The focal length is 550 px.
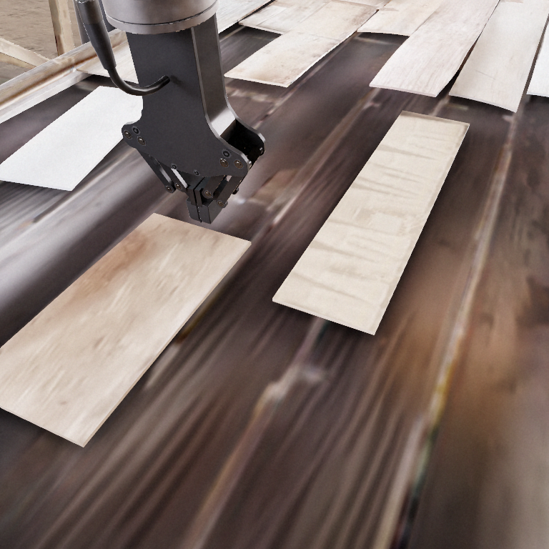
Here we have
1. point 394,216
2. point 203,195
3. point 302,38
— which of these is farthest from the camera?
point 302,38

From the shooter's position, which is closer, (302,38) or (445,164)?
(445,164)

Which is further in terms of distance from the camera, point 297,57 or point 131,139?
point 297,57

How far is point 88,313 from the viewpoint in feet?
1.051

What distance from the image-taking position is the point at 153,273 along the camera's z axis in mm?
348

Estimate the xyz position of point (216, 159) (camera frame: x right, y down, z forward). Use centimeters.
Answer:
(-3.5, -6.8, 32.8)

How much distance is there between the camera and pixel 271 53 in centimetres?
63.3

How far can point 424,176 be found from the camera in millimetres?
442

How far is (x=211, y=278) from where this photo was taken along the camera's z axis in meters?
0.346

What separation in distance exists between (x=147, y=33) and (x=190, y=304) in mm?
148

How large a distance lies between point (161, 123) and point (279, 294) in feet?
0.405

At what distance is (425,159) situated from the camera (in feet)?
1.517

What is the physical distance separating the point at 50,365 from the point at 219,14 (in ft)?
1.950

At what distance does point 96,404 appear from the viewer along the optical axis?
0.894 feet

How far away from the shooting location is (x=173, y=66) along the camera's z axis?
292 mm

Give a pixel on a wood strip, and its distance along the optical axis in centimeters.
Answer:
(443, 47), 63.3 centimeters

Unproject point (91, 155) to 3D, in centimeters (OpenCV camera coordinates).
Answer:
(-15.2, -9.9, 46.0)

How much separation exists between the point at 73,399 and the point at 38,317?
0.219 ft

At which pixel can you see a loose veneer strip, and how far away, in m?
(420,149), 0.475 m

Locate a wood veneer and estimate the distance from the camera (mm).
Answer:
(154, 286), 339 mm
